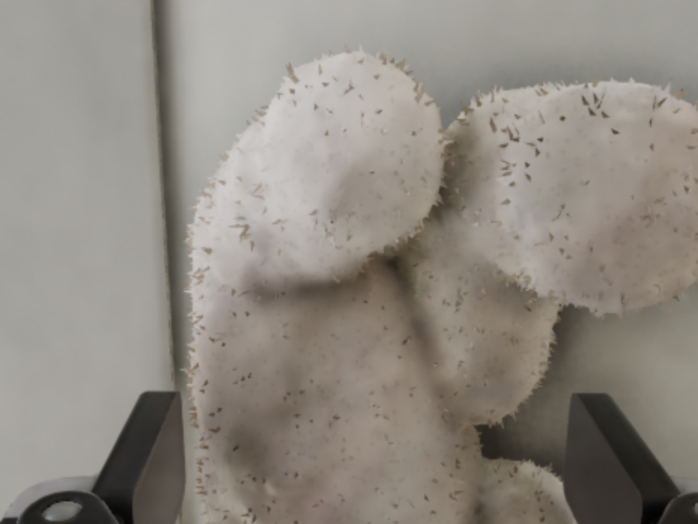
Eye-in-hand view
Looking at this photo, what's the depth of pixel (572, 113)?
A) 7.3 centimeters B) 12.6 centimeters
B
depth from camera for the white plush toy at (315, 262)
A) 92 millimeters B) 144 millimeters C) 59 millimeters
B
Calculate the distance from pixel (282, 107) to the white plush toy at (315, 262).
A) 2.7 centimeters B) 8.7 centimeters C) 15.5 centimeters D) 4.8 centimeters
A
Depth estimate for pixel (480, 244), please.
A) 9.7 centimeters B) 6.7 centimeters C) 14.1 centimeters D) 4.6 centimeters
C
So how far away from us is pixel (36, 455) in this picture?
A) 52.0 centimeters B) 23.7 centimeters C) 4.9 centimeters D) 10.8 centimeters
B
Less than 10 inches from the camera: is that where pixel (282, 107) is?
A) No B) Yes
B
